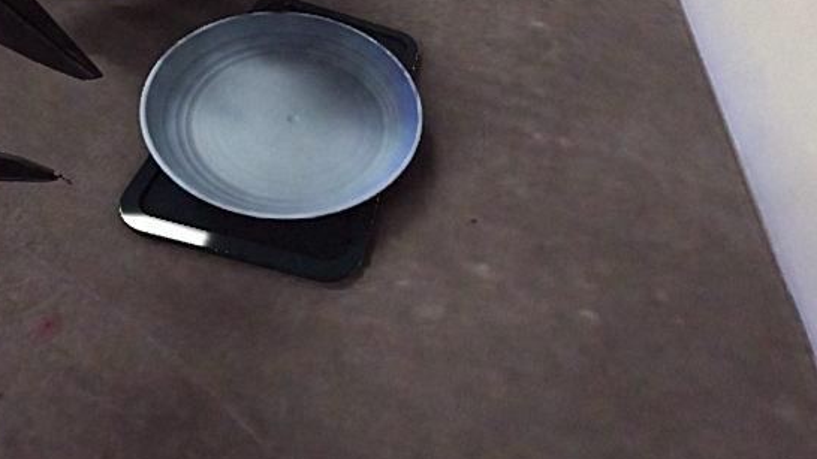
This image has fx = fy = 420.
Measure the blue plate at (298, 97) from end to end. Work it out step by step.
True size ≈ 19.9 cm
Endpoints: (141, 115), (421, 115)
Size in pixels = 421 − 141 = 280 px
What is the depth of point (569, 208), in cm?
36.3
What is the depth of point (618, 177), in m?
0.396
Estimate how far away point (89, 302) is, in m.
0.247
